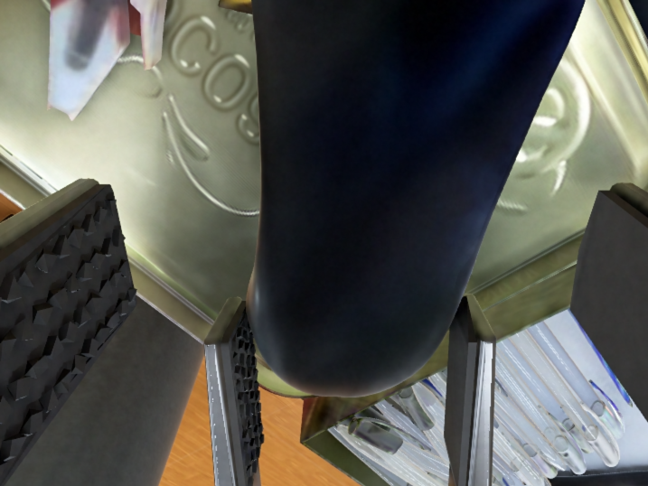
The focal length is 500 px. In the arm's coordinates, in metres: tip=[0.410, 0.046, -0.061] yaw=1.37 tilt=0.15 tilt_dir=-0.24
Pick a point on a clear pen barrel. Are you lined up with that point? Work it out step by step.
Clear pen barrel: pixel (510, 445)
Going straight down, the gripper lands at: (353, 231)
Offset right in the picture ~ 0.086 m
Offset up in the picture ~ -0.189 m
Picture right, in the arm's axes = (cos(yaw), sin(yaw)) = (cos(1.37), sin(1.37)) = (0.199, 0.980)
Picture up, in the arm's axes = (-sin(yaw), cos(yaw)) = (-0.980, 0.199)
Move = offset right * picture right + offset up * picture up = 0.086 * (0.199, 0.980) + (-0.189) * (-0.980, 0.199) = (0.202, 0.047) m
New position = tip + move = (0.410, 0.046) + (0.202, 0.047) = (0.612, 0.093) m
Distance to move = sqrt(0.202**2 + 0.047**2) = 0.207 m
Lined up (within 0.02 m)? 0.207 >= 0.02, so no
